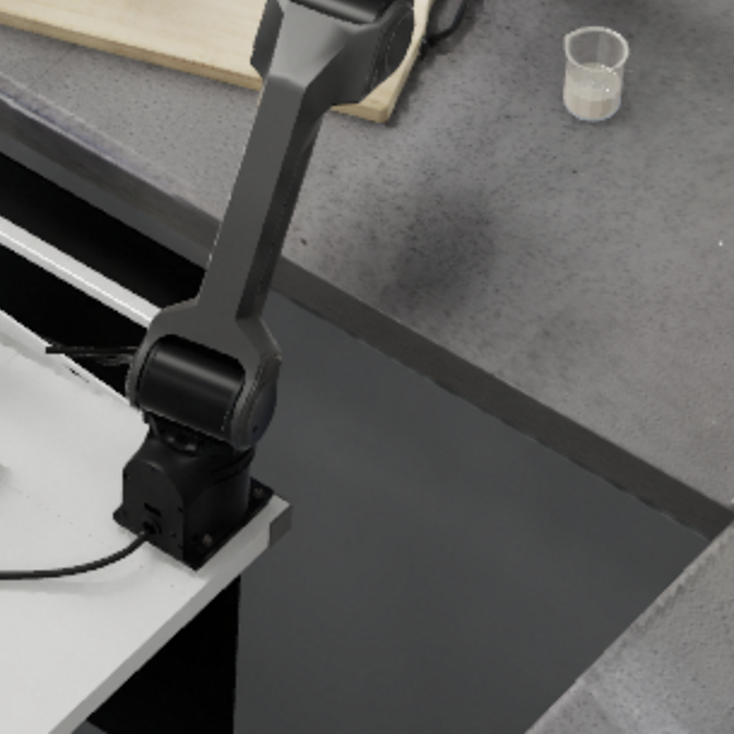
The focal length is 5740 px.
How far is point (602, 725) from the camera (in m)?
3.993
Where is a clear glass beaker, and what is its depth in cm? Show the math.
Position in the image: (583, 95)
Edge pixels: (593, 120), (597, 26)
Apparent size = √((597 − 593)² + (120 − 26)²) = 94 px
Real size ≈ 7.2 cm
Depth = focal length × real size ÷ apparent size = 5740 × 7.2 ÷ 94 = 439.7 cm
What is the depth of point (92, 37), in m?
4.438
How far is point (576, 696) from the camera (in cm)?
401.0
